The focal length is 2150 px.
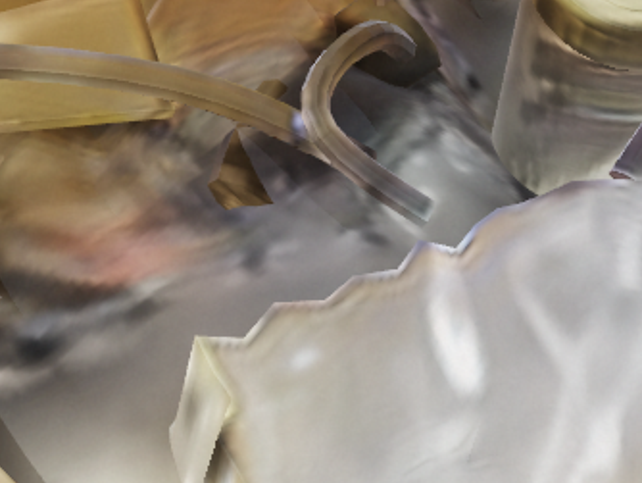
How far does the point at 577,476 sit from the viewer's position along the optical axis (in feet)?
1.29

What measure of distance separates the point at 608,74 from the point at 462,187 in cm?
8.5

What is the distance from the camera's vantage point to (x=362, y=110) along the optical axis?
0.54 meters

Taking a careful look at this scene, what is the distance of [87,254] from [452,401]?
0.18 m

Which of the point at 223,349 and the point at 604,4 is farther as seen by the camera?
the point at 604,4

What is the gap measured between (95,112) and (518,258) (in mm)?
165

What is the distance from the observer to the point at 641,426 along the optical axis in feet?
1.32

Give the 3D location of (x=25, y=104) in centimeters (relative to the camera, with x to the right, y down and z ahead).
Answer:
(-7.0, -3.2, 51.2)

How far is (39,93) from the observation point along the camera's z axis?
0.51 metres

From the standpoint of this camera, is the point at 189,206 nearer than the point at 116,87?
No

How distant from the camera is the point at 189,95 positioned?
459mm

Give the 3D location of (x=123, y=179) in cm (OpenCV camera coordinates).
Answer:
(-5.0, -1.6, 54.6)

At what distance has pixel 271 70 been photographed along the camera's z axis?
0.56 metres

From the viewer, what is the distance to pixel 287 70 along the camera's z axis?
0.55m

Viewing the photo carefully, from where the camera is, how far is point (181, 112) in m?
0.55

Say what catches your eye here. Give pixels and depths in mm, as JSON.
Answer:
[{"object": "crumpled white bag", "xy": [523, 451], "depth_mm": 379}]

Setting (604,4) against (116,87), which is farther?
(116,87)

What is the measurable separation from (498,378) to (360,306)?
0.101ft
